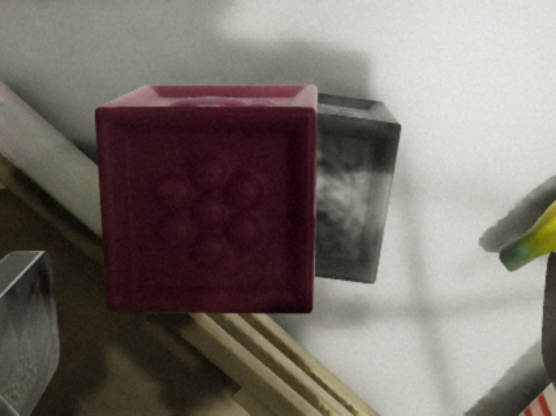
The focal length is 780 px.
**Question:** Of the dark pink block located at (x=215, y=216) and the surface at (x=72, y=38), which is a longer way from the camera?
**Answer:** The surface at (x=72, y=38).

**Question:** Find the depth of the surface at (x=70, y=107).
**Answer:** Around 11.7 inches.

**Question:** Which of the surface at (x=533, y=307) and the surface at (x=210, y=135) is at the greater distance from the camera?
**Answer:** The surface at (x=533, y=307).

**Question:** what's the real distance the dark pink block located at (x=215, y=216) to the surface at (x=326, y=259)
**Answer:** Around 2.7 inches.

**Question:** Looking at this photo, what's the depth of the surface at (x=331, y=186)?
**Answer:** Around 9.8 inches.

